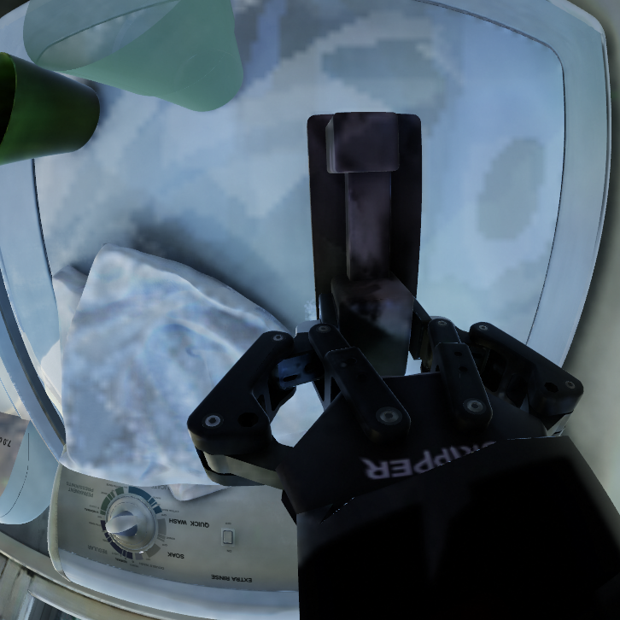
**Question:** How far from the camera would you say the spot at (305,190) is?
**Answer:** 217 millimeters

**Question:** What is the distance between the camera and the dark blocky holder @ (367,147)?
**Answer:** 109 millimeters

**Question:** Let me know the depth of the spot at (603,478).
**Answer:** 247 millimeters

**Question:** Has the spot at (248,301) got more than 350 millimeters of space between it and the camera?
**Answer:** nope

**Question:** From where this photo was taken, how far away is the spot at (307,353)?
**Answer:** 123 millimeters

**Question:** Find the depth of the spot at (58,166).
**Answer:** 195 millimeters

**Question:** What's the camera depth reading for the spot at (570,154)?
**Answer:** 209 millimeters

